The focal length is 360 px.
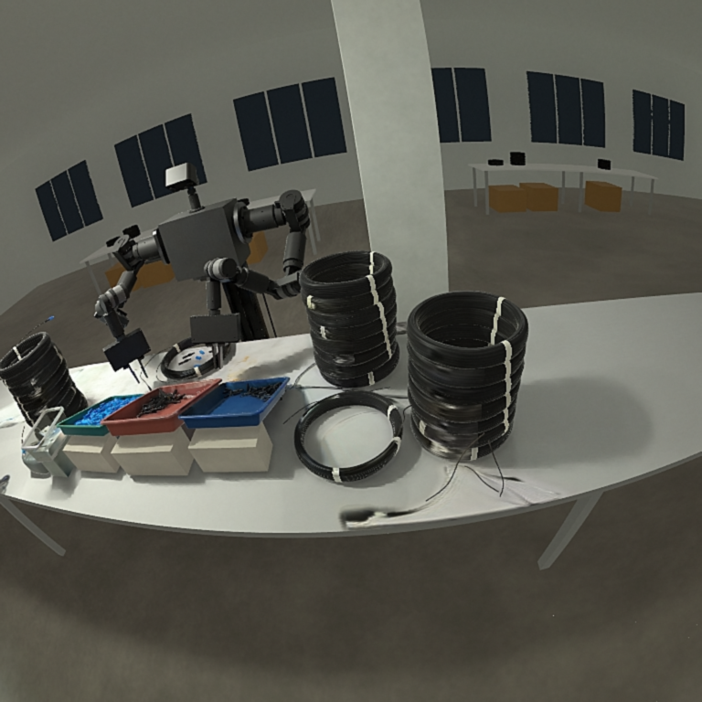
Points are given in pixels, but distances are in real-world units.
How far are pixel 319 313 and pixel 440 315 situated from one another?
11.92 inches

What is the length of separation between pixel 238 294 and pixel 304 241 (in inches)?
22.48

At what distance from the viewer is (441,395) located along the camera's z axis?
2.207 ft

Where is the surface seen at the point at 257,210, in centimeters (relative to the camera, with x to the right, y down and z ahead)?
(-34.6, -51.8, 123.1)

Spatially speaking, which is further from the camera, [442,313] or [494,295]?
[442,313]

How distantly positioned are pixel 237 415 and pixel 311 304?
33.3 cm

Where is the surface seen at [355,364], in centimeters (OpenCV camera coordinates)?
(1.1, 3.6, 97.2)

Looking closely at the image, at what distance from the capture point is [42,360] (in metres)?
0.895

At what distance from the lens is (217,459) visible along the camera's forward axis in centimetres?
80.9

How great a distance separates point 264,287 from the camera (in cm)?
114.6

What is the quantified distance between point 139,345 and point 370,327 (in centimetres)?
80.7

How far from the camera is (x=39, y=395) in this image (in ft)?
2.920

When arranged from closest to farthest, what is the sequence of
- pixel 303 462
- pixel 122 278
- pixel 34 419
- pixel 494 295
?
pixel 494 295 < pixel 303 462 < pixel 34 419 < pixel 122 278

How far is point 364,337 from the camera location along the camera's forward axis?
0.930 metres

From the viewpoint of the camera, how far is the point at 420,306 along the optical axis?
2.506 feet

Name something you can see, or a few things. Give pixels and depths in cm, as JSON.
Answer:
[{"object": "red tray", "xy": [168, 422], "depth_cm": 79.4}, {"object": "black cable coil", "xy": [304, 458], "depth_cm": 79.6}, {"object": "ring", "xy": [368, 343], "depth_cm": 93.6}, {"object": "blue tray", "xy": [197, 418], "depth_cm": 78.6}]

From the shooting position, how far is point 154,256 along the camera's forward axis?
1311 mm

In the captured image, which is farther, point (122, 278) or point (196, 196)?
point (122, 278)
